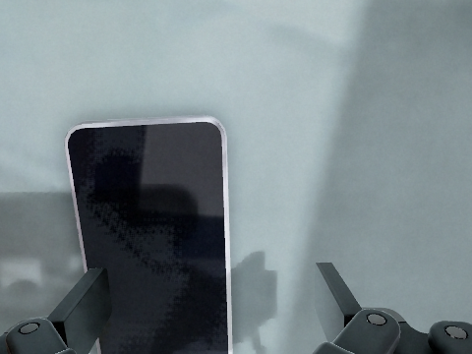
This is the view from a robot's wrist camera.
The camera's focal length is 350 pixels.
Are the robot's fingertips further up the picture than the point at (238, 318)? Yes
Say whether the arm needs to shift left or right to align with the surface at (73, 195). Left
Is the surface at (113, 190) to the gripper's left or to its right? Left
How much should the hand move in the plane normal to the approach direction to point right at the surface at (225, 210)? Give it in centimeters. 0.5 centimeters to the right and 1.8 centimeters up
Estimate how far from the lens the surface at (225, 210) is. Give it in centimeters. 18.8 centimeters
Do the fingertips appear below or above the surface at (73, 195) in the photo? Below
